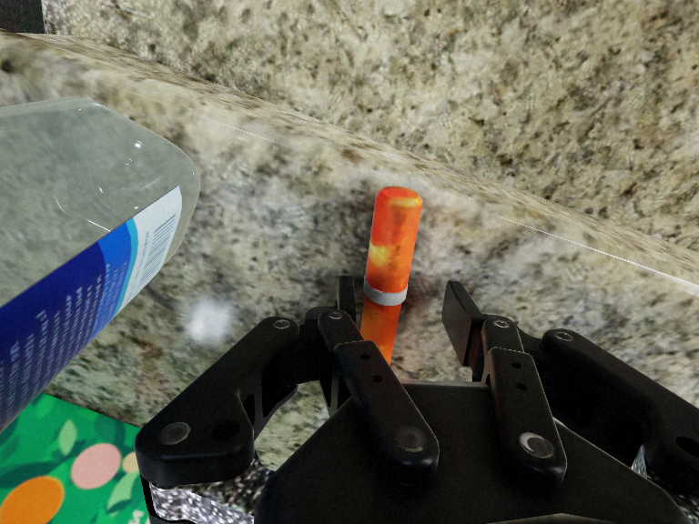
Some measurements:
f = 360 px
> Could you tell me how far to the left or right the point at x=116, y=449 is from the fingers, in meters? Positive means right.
-0.175
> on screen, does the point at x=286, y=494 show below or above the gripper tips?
below
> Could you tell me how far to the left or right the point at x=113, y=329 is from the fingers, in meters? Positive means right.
-0.158
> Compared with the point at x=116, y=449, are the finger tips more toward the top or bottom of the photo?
top
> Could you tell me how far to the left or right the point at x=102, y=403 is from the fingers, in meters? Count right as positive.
-0.189
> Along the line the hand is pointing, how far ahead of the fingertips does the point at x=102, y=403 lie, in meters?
0.039
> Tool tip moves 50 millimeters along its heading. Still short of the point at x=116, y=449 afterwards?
no
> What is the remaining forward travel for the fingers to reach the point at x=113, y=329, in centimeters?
2.5
